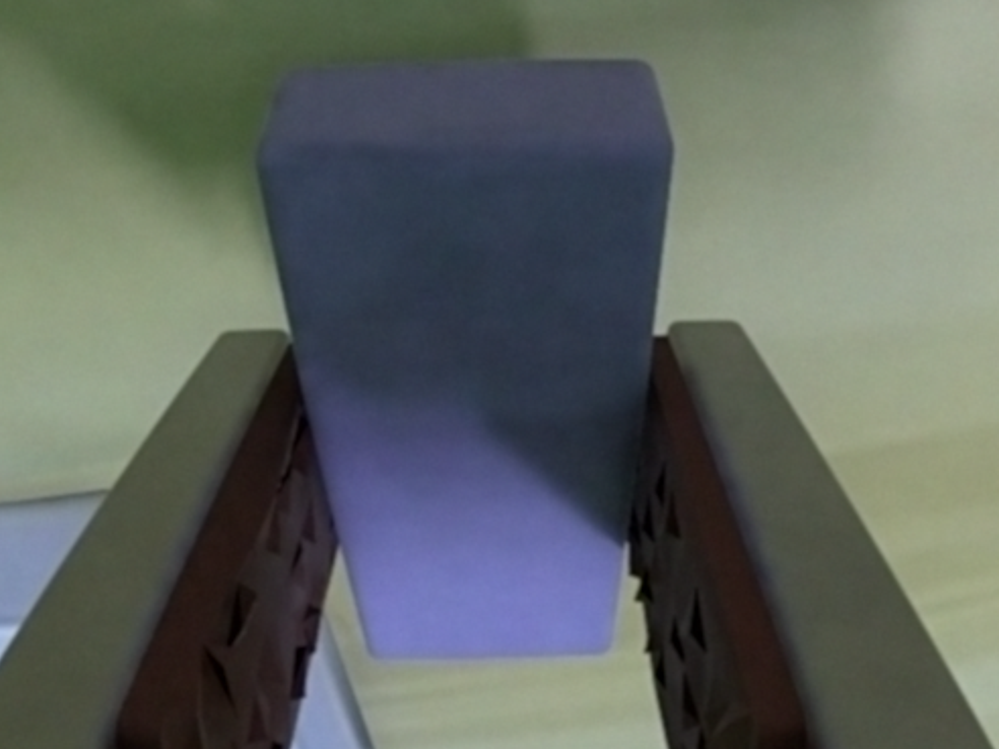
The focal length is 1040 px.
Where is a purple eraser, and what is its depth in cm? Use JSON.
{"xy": [453, 530], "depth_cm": 7.2}
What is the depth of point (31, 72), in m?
0.100
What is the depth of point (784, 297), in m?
0.125
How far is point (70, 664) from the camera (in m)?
0.038
